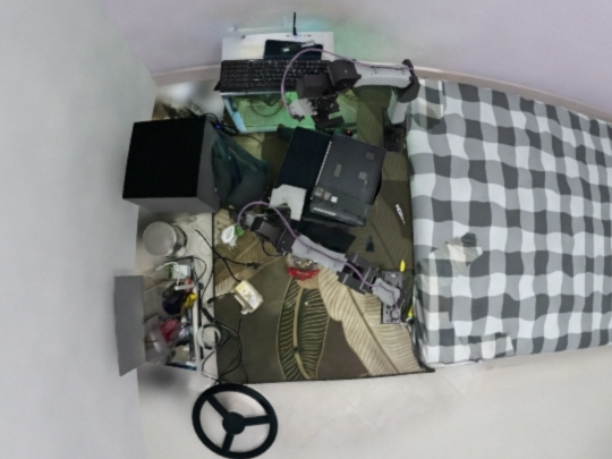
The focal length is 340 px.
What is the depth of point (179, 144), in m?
1.115
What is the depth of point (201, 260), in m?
1.422
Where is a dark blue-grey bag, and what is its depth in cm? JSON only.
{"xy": [236, 186], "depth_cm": 136.2}
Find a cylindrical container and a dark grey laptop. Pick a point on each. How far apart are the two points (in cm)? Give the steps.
Cylindrical container: pixel (164, 238), depth ≈ 123.1 cm
Dark grey laptop: pixel (338, 171), depth ≈ 124.4 cm
Offset across the image ≈ 72.2 cm
Depth offset = 124.4 − 123.1 = 1.3 cm
Straight-line distance = √(offset across the image² + depth offset²) = √(72.2² + 1.3²) = 72.2 cm
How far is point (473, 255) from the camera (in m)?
1.412
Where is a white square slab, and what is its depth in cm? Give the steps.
Pixel: (297, 198)
Edges: (271, 198), (302, 204)
Span in the image = √((302 − 271)² + (204 − 198)²) = 32 px
True span ≈ 12.2 cm
Depth = focal length × true span / span in the image = 340 × 12.2 / 32 = 129.6 cm
